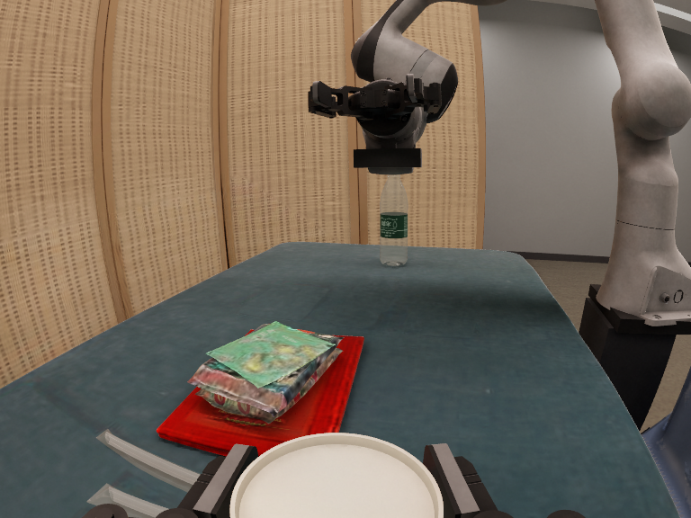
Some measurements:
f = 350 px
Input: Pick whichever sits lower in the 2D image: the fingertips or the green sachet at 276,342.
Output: In the 2D image, the fingertips appear lower than the green sachet at 276,342.
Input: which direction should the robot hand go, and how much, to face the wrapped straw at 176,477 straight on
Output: I'd say 13 centimetres left and 10 centimetres down.
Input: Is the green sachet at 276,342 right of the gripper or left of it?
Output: Easy: left.
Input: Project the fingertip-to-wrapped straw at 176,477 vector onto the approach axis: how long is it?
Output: About 10 centimetres, forward only.
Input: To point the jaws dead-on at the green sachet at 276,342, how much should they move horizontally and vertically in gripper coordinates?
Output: Move 7 centimetres left and 3 centimetres down.
